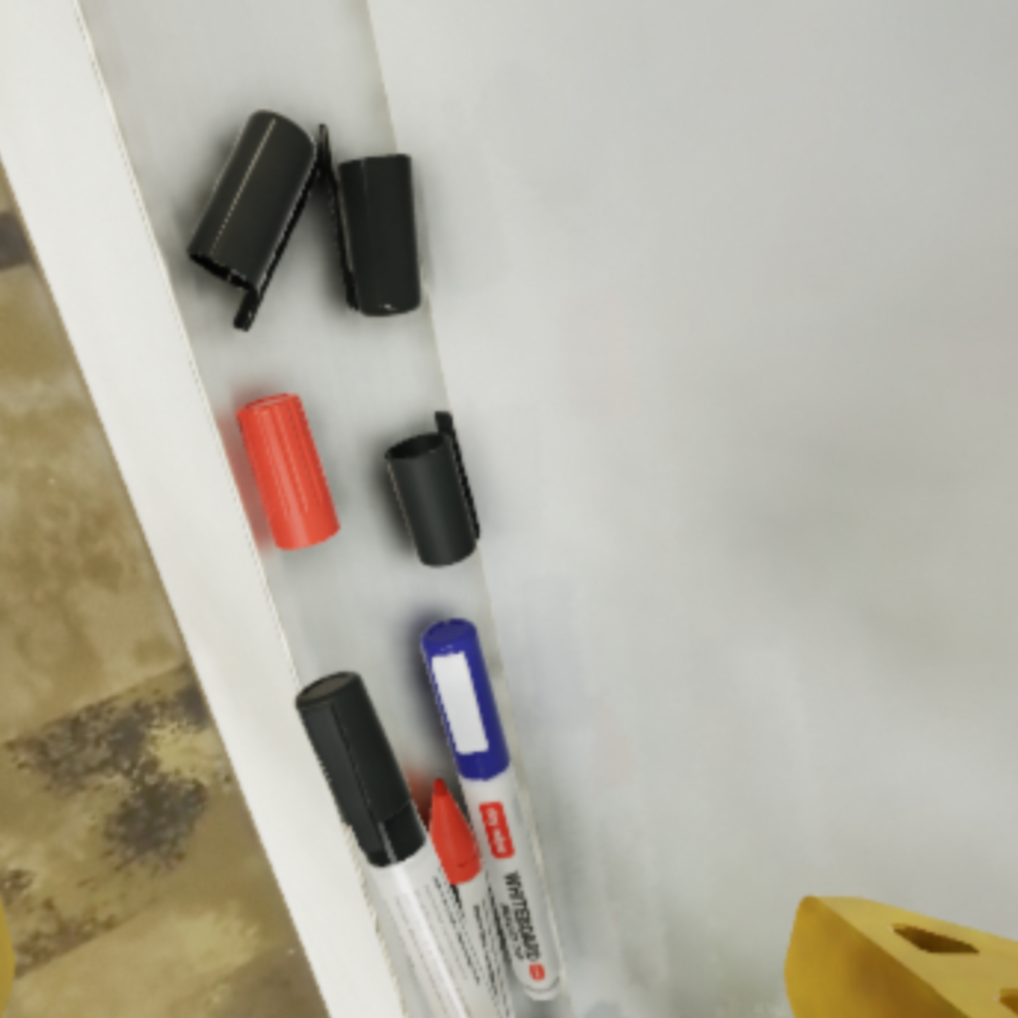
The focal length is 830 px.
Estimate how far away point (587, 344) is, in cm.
15.4
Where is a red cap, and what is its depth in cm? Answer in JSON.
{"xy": [291, 480], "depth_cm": 18.2}
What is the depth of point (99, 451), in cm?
95.6
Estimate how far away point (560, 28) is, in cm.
13.1
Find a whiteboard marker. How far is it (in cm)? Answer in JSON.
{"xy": [457, 1016], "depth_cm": 18.8}
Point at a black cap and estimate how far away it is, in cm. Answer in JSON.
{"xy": [238, 241], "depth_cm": 16.2}
